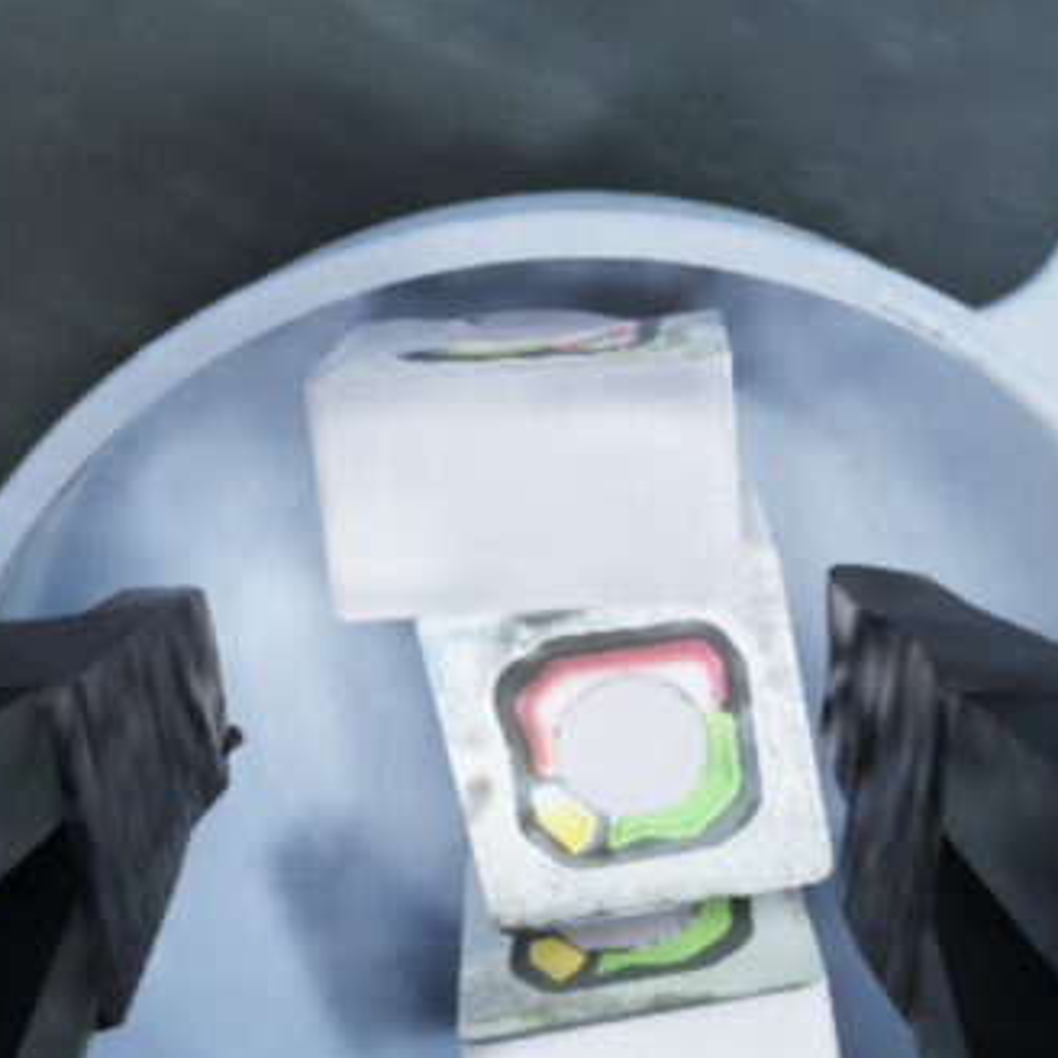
Judging by the image, how wide do you think the white sushi slice at (x=549, y=501) is? (in inches) Leave out the unit.
Answer:
1.4
how far away is the white sushi slice at (x=549, y=501) from the camera in this shot
(in inches) Leave out the unit.
Answer:
5.7
